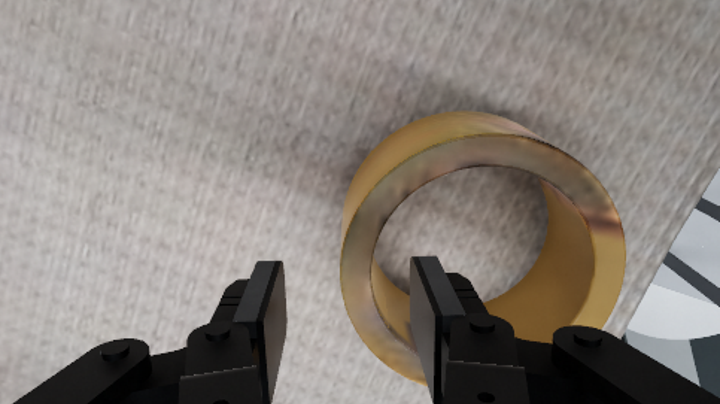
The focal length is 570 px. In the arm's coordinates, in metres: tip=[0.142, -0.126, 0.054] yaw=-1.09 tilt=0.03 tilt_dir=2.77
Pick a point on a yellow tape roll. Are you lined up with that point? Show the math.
Yellow tape roll: at (585, 270)
Where the gripper would land: (349, 243)
Gap right in the image ≈ 0.082 m
Gap up in the image ≈ -0.015 m
Image right, in the arm's axes = (cos(yaw), sin(yaw)) = (cos(-1.09), sin(-1.09)) = (0.462, -0.887)
Image up, in the arm's axes = (-sin(yaw), cos(yaw)) = (0.887, 0.462)
Move = gap right × image right + gap up × image up = 0.082 × (0.462, -0.887) + (-0.015) × (0.887, 0.462) = (0.025, -0.080) m
Goal = tip + move = (0.142, -0.126) + (0.025, -0.080) = (0.167, -0.206) m
Length of the move = √(0.025² + (-0.080)²) = 0.084 m
Lined up (within 0.02 m)? 0.084 ≥ 0.02, so no
